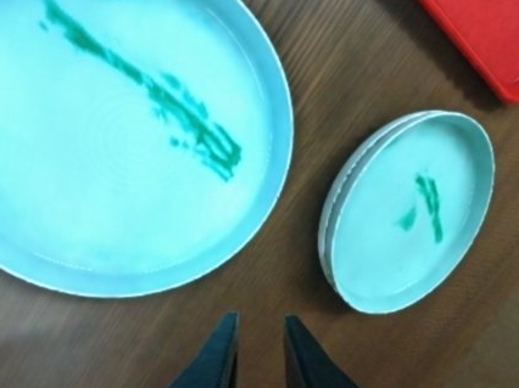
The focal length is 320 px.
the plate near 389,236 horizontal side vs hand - right
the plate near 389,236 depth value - 11in
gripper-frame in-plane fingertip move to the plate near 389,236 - right by 5in, down by 2in
